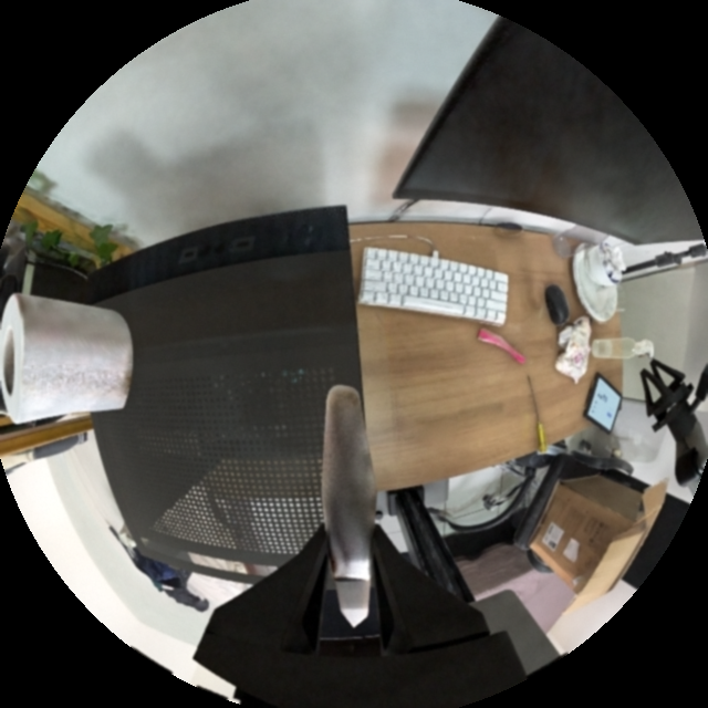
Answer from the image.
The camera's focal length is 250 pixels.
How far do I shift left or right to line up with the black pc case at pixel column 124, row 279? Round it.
20 cm to the left
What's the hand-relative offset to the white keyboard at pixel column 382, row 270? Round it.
5 cm to the right; 19 cm up; 35 cm forward
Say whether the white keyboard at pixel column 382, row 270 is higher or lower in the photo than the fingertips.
higher
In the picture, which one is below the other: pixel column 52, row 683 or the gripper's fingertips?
pixel column 52, row 683
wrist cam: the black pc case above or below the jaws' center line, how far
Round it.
14 cm up
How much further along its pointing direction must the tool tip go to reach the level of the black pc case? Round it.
7 cm
